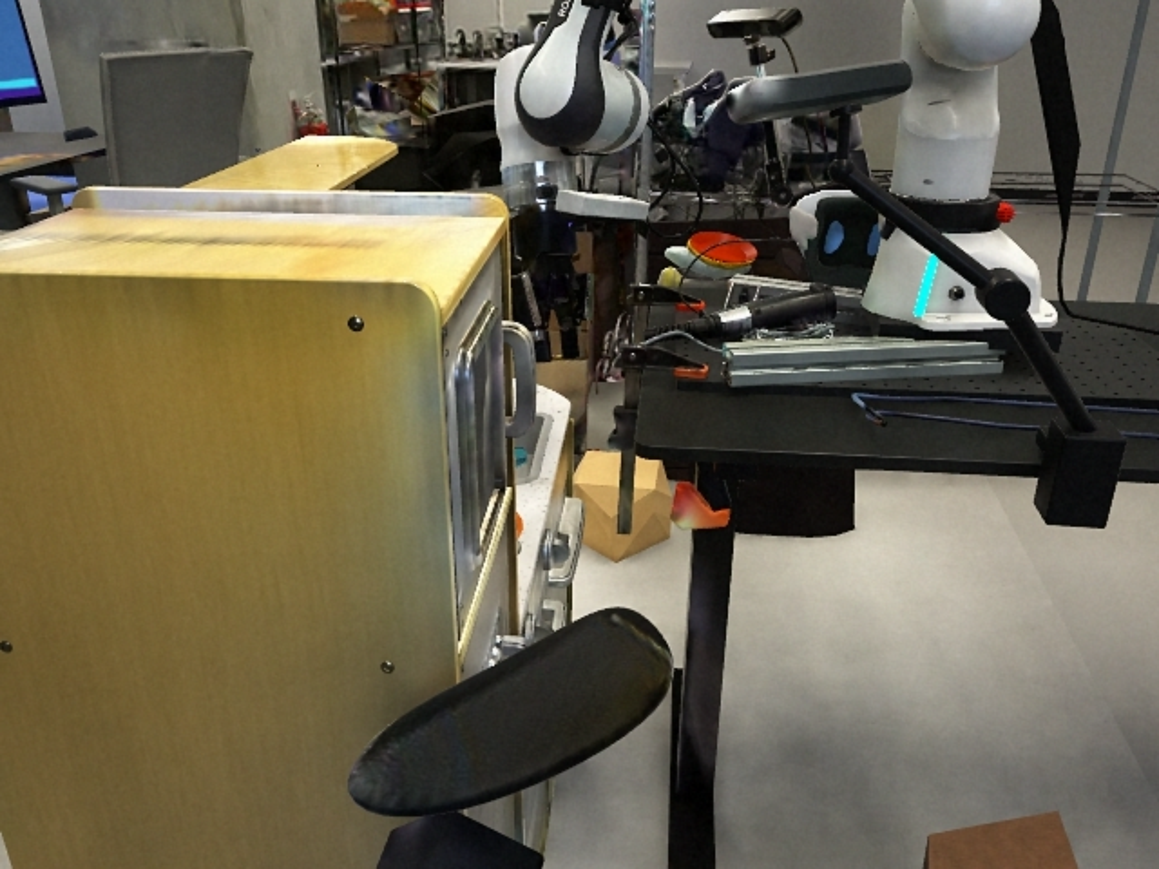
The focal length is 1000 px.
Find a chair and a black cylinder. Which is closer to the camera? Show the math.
Chair: pixel (448, 734), depth ~ 56.0 cm
Black cylinder: pixel (763, 310), depth ~ 126.3 cm
Compare the depths: 56.0 < 126.3
Answer: chair
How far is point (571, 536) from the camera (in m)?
1.495
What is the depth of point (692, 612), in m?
1.401
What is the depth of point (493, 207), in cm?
84.7
